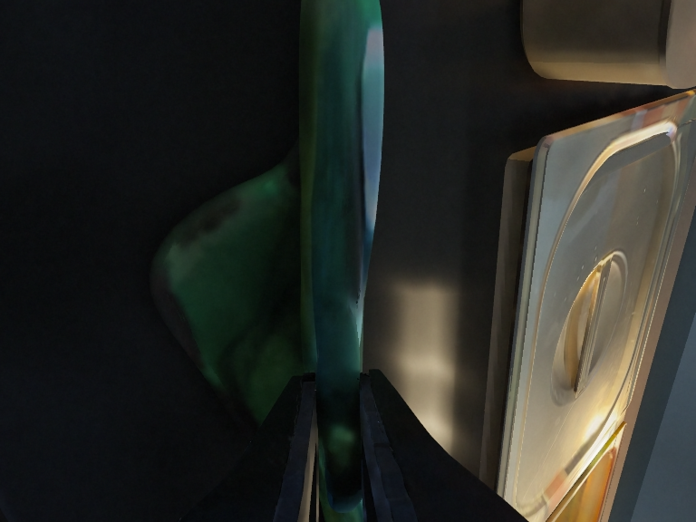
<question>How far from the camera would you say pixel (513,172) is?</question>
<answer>21.8 centimeters</answer>
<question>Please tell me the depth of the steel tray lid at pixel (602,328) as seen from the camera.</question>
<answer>38.0 centimeters</answer>
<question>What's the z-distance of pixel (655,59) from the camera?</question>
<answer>16.1 centimeters</answer>
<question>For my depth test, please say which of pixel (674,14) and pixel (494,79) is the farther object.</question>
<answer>pixel (494,79)</answer>
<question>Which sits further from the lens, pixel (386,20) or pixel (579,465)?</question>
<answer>pixel (579,465)</answer>
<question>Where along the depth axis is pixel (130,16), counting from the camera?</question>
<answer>10.0 centimeters</answer>
